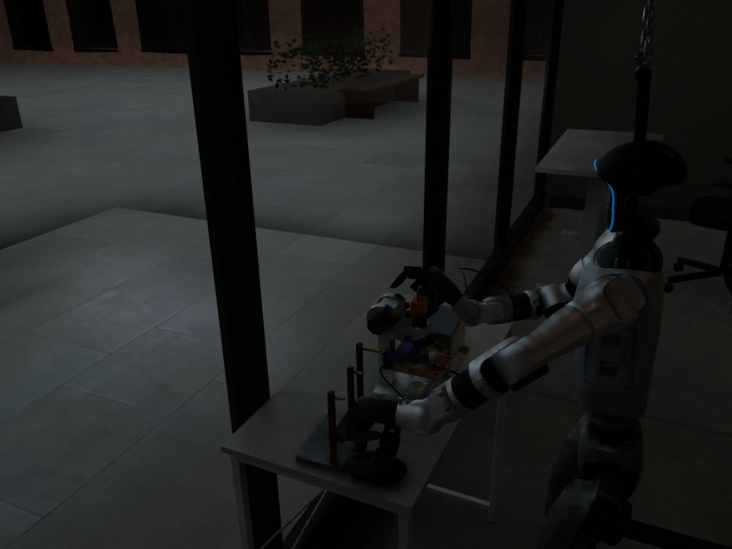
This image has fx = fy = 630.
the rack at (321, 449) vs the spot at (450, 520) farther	The spot at (450, 520)
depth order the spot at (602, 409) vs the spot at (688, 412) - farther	The spot at (688, 412)
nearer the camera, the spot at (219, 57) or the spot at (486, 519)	The spot at (219, 57)
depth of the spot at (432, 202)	8.3 feet
